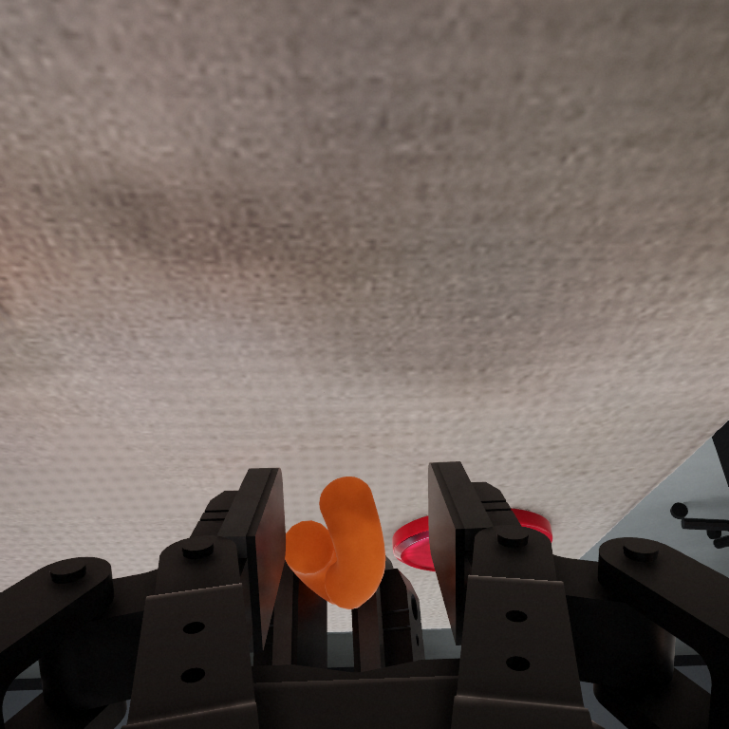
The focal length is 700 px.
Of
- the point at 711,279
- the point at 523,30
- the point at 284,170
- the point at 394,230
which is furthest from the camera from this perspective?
the point at 711,279

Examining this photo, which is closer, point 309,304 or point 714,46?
point 714,46

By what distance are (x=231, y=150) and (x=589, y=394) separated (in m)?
0.185

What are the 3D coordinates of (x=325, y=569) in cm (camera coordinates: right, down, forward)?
(-1.0, 5.1, 17.4)

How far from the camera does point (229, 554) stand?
11.0 centimetres

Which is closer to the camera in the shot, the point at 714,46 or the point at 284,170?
the point at 714,46

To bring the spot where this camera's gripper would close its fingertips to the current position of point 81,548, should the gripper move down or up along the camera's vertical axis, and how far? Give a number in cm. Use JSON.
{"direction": "down", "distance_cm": 8.1}

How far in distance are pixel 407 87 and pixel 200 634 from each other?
0.129 m

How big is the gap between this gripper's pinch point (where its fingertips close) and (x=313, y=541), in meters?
0.021

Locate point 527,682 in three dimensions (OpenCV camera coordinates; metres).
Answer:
(0.016, 0.032, 0.070)

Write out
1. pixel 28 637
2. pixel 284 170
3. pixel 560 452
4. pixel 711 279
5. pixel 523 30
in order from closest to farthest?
pixel 28 637
pixel 523 30
pixel 284 170
pixel 711 279
pixel 560 452

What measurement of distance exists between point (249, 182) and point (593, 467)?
0.818 ft

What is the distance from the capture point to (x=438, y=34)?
0.152 metres

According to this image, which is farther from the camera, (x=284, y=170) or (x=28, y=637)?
(x=284, y=170)

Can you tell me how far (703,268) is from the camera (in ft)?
0.735

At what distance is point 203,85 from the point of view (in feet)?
0.525

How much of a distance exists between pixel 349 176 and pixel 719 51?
9.1 centimetres

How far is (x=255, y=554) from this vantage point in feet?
0.392

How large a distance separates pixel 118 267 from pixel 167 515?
0.713ft

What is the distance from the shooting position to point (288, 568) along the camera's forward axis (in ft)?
0.606

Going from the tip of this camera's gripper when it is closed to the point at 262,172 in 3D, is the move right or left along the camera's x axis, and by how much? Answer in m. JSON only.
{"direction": "left", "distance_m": 0.025}

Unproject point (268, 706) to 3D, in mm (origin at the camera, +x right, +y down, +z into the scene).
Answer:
(-11, 37, 77)

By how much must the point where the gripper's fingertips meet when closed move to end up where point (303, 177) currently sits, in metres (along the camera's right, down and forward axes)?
(-0.014, -0.082, 0.034)

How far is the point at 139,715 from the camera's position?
0.067m

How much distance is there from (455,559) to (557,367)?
16.7 cm

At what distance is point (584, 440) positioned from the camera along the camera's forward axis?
1.087 ft

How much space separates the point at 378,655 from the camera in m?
0.167
